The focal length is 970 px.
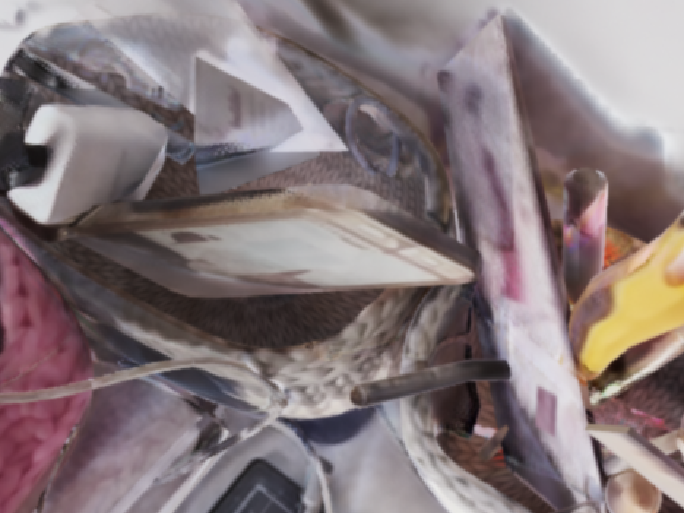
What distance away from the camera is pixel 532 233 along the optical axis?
0.33m

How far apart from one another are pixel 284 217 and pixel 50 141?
0.366 feet

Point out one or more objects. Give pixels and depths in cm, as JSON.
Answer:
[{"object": "wooden offcuts", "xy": [681, 487], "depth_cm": 24.8}, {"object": "flat slab", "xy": [222, 227], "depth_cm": 33.6}, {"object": "tall thin card", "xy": [513, 215], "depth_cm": 34.0}]

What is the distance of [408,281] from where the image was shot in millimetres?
354

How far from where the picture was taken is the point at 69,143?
1.220ft

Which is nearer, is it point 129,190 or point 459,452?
point 129,190

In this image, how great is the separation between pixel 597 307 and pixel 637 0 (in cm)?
9.4

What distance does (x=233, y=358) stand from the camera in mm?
363

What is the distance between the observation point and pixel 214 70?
0.37 meters

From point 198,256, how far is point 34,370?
73 mm

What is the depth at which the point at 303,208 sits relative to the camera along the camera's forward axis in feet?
1.00

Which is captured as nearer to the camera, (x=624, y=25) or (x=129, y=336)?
(x=624, y=25)

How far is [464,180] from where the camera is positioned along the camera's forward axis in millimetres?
374

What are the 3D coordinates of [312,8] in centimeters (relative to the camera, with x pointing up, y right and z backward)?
(10.8, -1.3, -42.2)

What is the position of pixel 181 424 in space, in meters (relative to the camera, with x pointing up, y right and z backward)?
(-0.074, -0.070, -0.426)

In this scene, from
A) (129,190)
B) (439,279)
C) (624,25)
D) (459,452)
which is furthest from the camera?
(459,452)

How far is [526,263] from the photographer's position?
0.34m

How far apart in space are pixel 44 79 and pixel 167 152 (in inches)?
2.40
